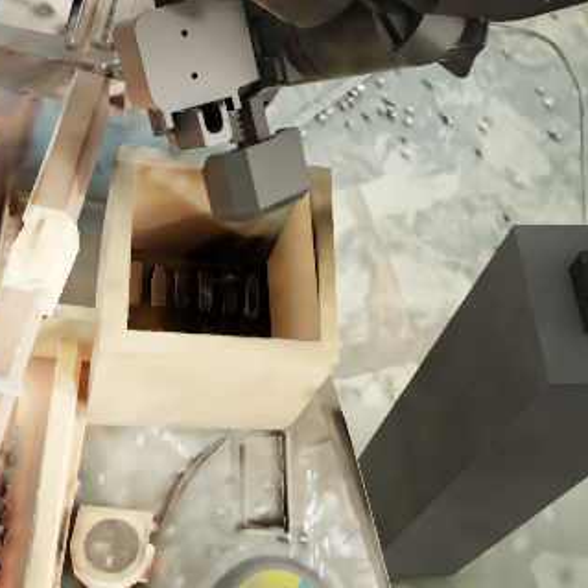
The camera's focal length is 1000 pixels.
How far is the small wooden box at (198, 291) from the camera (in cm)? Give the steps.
Actual size ≈ 14.7 cm
Edge pixels: (98, 283), (337, 304)
Size in pixels = sqrt((337 - 98)^2 + (304 - 283)^2) = 240 px
Depth = focal length * actual size / size in pixels = 1000 * 14.7 / 240 = 61.2 cm
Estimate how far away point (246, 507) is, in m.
0.671
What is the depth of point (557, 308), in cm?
79.3
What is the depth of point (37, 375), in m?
0.695
